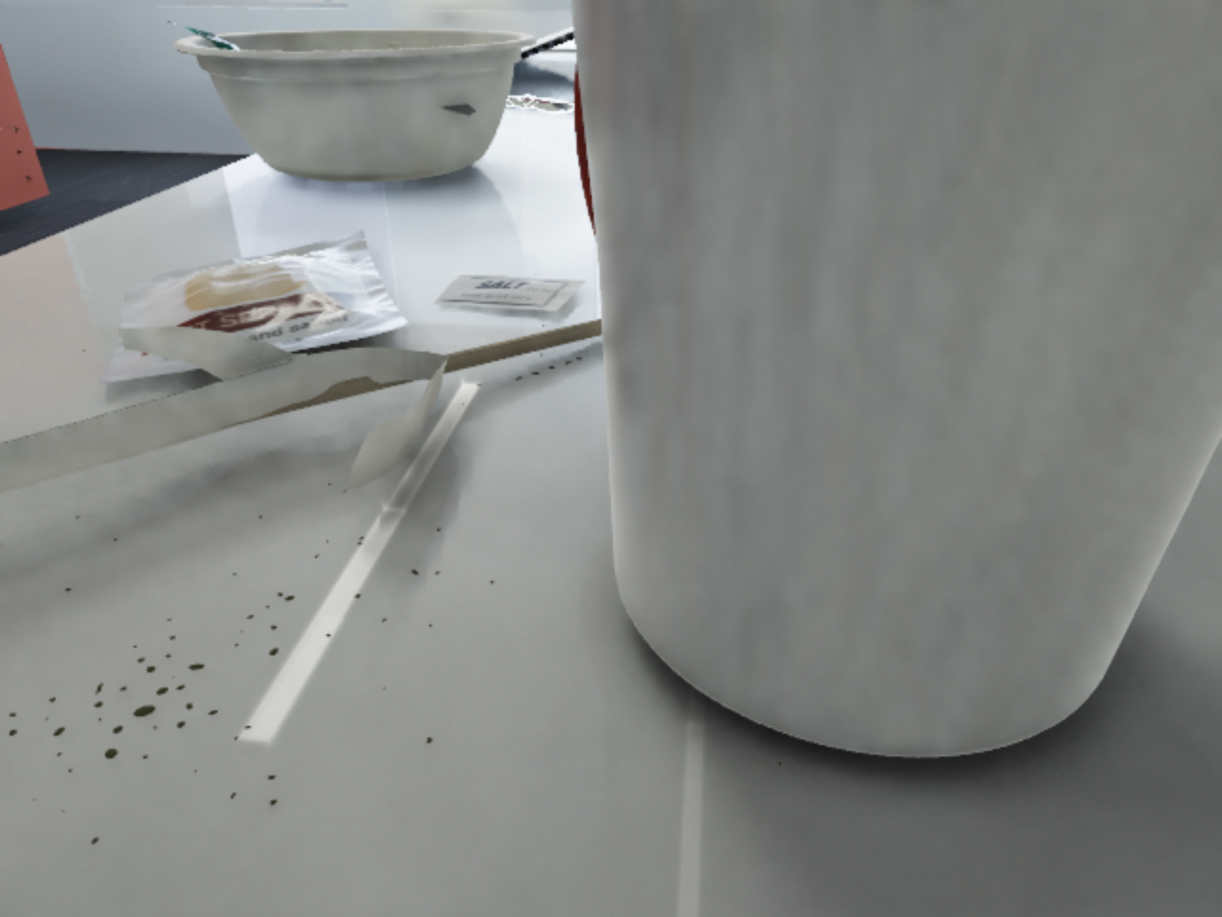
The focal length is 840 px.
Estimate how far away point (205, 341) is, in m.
0.169
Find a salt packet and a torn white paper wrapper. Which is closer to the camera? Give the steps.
Salt packet: at (535, 293), depth ≈ 24.2 cm
Torn white paper wrapper: at (249, 363), depth ≈ 17.4 cm
Comparison: 17.4 < 24.2
Closer: torn white paper wrapper
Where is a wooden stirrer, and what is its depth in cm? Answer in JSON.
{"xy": [514, 344], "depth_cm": 20.0}
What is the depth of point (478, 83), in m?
0.354
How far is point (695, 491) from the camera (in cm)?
9.4
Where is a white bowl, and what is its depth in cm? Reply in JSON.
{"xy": [335, 111], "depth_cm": 33.3}
